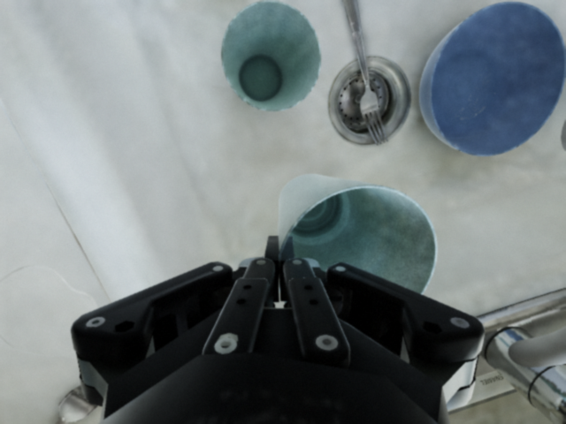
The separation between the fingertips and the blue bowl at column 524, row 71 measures 44.2 centimetres.
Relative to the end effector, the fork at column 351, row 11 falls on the right.
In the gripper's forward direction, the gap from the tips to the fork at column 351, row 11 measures 25.8 centimetres.
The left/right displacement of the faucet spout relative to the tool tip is 17.8 centimetres right.
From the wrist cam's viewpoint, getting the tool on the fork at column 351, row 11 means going up.
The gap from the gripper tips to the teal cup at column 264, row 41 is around 26.1 centimetres.
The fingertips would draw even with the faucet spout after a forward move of 1.1 centimetres.
